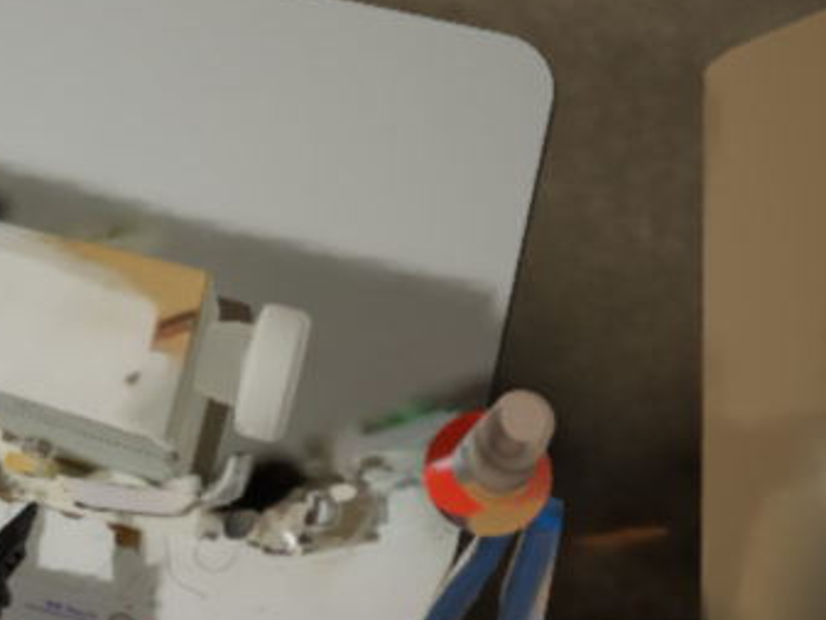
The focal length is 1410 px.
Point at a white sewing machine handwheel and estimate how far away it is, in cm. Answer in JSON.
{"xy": [270, 371], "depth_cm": 77.7}
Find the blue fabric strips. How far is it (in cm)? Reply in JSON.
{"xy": [530, 577], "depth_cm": 94.1}
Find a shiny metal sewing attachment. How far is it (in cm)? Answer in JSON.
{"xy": [324, 515], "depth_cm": 92.0}
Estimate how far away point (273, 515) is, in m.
0.97
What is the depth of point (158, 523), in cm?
97.7
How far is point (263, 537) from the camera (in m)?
0.95
